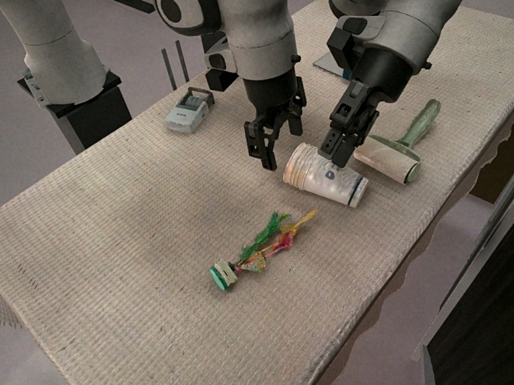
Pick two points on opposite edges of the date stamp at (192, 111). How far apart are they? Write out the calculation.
True span ≈ 6.7 cm
Opposite edges: (177, 101), (203, 119)
Apparent span = √((203 − 177)² + (119 − 101)²) = 32 px
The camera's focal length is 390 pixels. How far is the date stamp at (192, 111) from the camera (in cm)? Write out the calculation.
Distance from the camera = focal length × true span / apparent span = 390 × 6.7 / 32 = 81.7 cm
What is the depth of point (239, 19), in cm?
46.5
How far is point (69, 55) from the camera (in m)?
0.83
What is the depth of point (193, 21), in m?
0.48
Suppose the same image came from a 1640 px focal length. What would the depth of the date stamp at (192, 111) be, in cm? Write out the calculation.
Distance from the camera = focal length × true span / apparent span = 1640 × 6.7 / 32 = 343.4 cm
